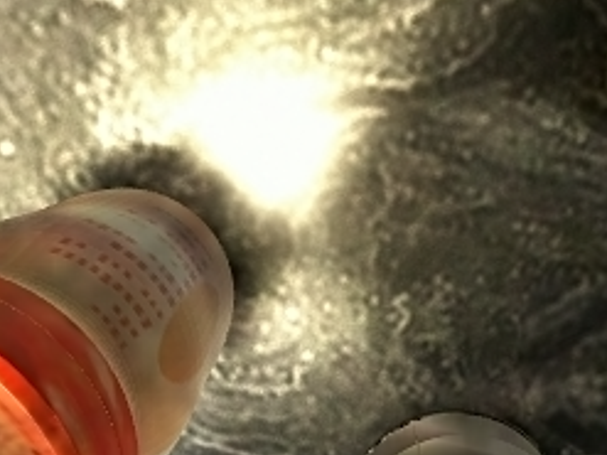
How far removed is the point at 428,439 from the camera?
0.900 feet

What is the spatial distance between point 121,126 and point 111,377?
0.152 meters

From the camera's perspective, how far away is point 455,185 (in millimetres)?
284

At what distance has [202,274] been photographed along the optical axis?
0.241 meters

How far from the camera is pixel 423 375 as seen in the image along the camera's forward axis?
0.965 ft

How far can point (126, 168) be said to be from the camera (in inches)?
11.35

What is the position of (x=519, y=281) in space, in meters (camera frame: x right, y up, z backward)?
(0.075, -0.019, -0.288)

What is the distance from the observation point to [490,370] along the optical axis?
0.961 ft

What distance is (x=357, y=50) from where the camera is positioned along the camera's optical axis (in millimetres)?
279

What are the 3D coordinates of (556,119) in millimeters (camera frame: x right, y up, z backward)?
(85, 36, -279)

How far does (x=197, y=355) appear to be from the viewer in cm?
20.8

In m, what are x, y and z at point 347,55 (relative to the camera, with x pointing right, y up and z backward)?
(0.015, 0.056, -0.280)

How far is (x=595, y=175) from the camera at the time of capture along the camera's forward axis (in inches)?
11.09
